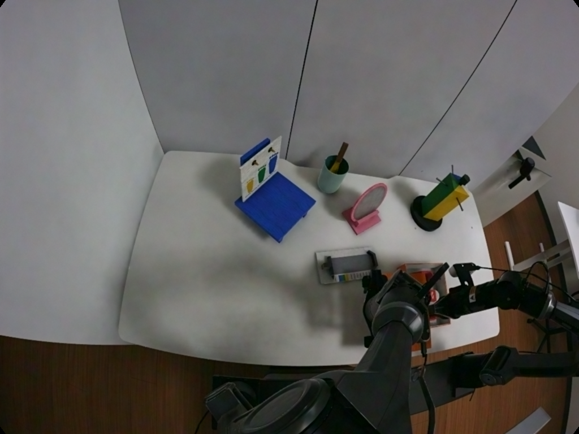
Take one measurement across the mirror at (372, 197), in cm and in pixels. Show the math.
Physical size ≈ 13.4 cm
Opposite edges: (351, 219), (386, 185)
Size in the image = √((386 - 351)² + (219 - 185)²) = 49 px
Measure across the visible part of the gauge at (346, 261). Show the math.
Physical size ≈ 8.4 cm
Opposite edges: (345, 249), (349, 280)
Size in the image = √((349 - 345)² + (280 - 249)²) = 31 px
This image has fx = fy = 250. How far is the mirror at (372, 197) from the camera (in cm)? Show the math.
Depth = focal length · physical size / size in the image = 250 · 13.4 / 49 = 68.4 cm
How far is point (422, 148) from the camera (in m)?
0.684
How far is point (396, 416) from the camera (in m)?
0.107
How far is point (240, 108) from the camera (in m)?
0.597
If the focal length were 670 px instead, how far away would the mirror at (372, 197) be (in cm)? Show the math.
Depth = focal length · physical size / size in the image = 670 · 13.4 / 49 = 183.2 cm
